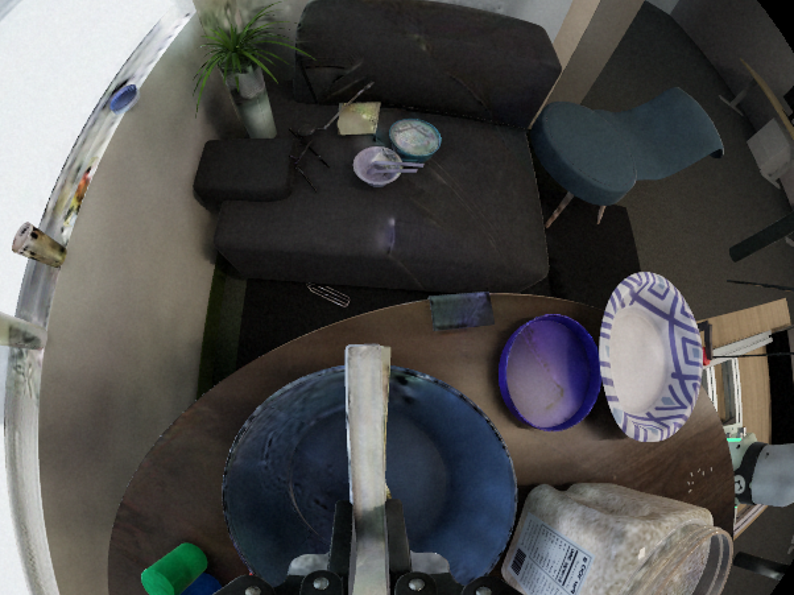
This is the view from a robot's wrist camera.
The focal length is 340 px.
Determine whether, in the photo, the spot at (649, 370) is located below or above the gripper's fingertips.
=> above
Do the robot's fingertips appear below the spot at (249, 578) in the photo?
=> no
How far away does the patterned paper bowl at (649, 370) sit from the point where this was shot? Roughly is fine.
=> roughly 24 cm
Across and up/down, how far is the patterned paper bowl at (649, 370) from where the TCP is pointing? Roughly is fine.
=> right: 27 cm, up: 0 cm
